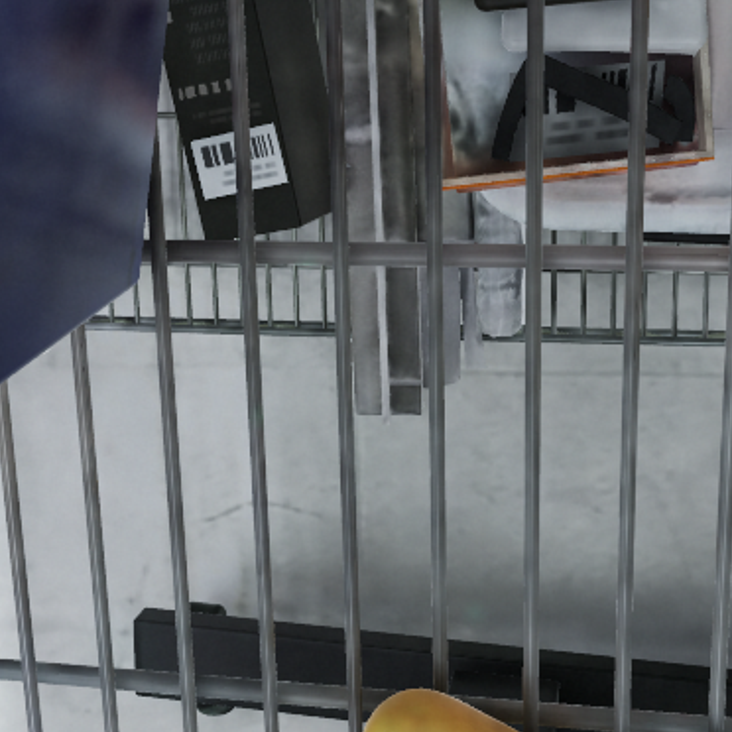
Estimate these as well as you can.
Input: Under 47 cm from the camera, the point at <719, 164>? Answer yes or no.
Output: No.
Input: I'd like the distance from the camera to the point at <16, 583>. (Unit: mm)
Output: 300 mm.
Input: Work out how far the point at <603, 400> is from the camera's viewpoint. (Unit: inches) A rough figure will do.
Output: 40 in.
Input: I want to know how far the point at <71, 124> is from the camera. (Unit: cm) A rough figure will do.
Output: 21 cm.
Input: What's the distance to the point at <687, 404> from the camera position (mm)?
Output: 991 mm.
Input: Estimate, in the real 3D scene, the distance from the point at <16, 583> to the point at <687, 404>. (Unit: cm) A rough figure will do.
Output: 77 cm.
